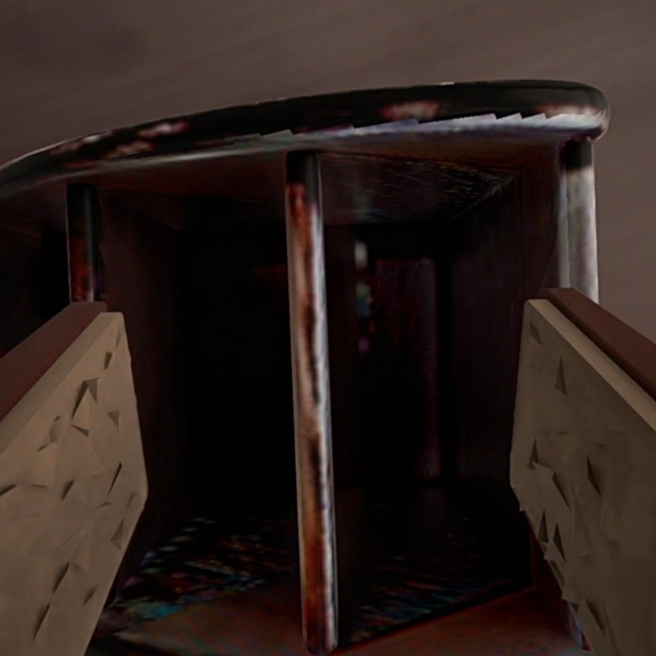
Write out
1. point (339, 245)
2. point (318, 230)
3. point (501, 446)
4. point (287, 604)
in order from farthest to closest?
point (339, 245) > point (501, 446) > point (287, 604) > point (318, 230)

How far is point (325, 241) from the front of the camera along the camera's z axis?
0.706 feet

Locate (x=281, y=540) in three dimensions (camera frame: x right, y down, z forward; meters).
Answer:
(-0.012, 0.056, 0.170)

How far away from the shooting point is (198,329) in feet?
0.707

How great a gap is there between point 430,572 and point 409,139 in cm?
9.6

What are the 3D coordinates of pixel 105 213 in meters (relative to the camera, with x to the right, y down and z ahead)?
(-0.048, -0.025, 0.139)

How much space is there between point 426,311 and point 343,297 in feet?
0.093

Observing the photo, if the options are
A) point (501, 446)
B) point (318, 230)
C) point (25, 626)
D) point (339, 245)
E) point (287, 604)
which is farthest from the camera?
point (339, 245)

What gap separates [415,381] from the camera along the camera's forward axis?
0.713 ft

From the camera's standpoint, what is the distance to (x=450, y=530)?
0.569 feet

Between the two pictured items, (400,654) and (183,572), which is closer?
(400,654)

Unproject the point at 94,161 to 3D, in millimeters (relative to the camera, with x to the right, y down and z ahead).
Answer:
(-42, -30, 117)

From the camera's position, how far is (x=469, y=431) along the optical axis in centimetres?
19.5

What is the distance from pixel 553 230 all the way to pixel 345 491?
0.414 feet

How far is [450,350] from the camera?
21.7 centimetres

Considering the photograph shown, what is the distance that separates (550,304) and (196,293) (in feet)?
0.541

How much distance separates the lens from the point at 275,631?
0.122 metres

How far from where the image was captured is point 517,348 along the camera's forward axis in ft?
0.467

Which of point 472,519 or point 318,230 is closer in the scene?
point 318,230

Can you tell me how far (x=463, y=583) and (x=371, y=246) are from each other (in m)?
0.113

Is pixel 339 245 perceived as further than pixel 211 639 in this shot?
Yes

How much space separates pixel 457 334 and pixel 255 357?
6.7 cm

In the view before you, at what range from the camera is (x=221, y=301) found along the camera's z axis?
21.5 centimetres
